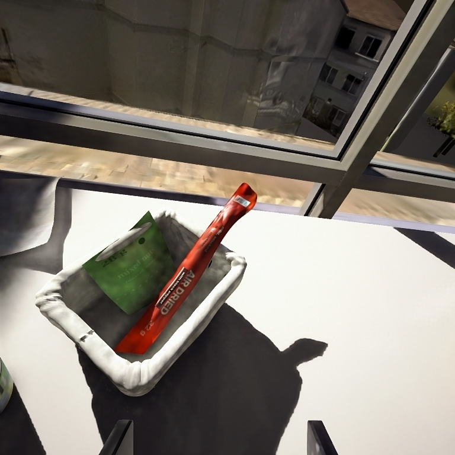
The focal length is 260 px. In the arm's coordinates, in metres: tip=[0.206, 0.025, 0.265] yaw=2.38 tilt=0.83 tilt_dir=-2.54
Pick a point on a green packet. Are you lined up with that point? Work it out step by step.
Green packet: pixel (122, 276)
Going straight down, the gripper lands at: (187, 451)
Gap right in the image ≈ -0.098 m
Gap up in the image ≈ 0.149 m
Image right, in the arm's axes = (cos(yaw), sin(yaw)) = (cos(2.38), sin(2.38)) = (-0.724, 0.690)
Image up, in the arm's axes = (-sin(yaw), cos(yaw)) = (-0.690, -0.724)
Move = gap right × image right + gap up × image up = -0.098 × (-0.724, 0.690) + 0.149 × (-0.690, -0.724) = (-0.032, -0.175) m
Goal = tip + move = (0.206, 0.025) + (-0.032, -0.175) = (0.174, -0.150) m
Length of the move = √((-0.032)² + (-0.175)²) = 0.178 m
Lined up (within 0.02 m)? 0.178 ≥ 0.02, so no
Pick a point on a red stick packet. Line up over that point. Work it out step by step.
Red stick packet: pixel (188, 281)
Going straight down, the gripper lands at: (187, 451)
Gap right in the image ≈ -0.022 m
Gap up in the image ≈ 0.150 m
Image right, in the arm's axes = (cos(yaw), sin(yaw)) = (cos(2.38), sin(2.38)) = (-0.724, 0.690)
Image up, in the arm's axes = (-sin(yaw), cos(yaw)) = (-0.690, -0.724)
Move = gap right × image right + gap up × image up = -0.022 × (-0.724, 0.690) + 0.150 × (-0.690, -0.724) = (-0.088, -0.124) m
Goal = tip + move = (0.206, 0.025) + (-0.088, -0.124) = (0.118, -0.099) m
Length of the move = √((-0.088)² + (-0.124)²) = 0.152 m
Lined up to begin with (within 0.02 m)? 0.152 ≥ 0.02, so no
